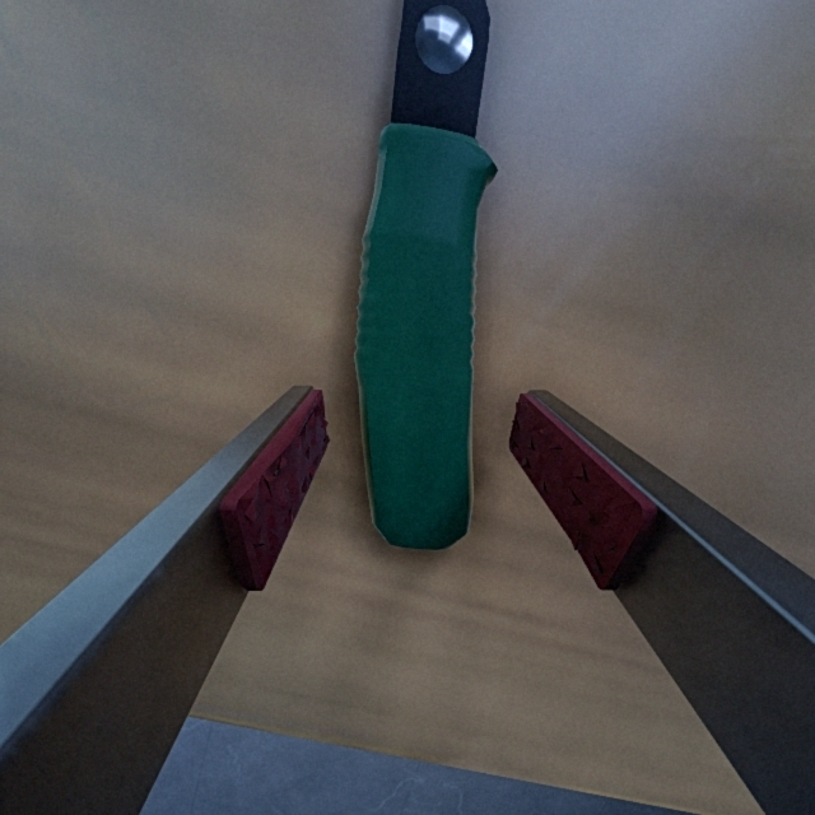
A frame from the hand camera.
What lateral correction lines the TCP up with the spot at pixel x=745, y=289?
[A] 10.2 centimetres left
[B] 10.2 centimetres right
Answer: [B] 10.2 centimetres right
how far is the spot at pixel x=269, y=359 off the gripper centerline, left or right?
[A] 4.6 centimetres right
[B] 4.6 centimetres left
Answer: [B] 4.6 centimetres left
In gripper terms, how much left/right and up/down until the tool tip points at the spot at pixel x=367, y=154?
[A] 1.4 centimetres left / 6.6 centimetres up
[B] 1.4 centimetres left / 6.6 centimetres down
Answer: [A] 1.4 centimetres left / 6.6 centimetres up
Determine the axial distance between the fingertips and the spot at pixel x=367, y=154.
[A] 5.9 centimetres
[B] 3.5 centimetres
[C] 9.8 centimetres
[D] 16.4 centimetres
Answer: [B] 3.5 centimetres
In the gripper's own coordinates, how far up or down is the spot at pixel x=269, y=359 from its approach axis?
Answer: 1.1 centimetres up.
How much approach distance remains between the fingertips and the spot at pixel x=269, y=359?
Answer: 2.0 centimetres.
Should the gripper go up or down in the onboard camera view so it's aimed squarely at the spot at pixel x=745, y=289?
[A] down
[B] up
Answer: [B] up
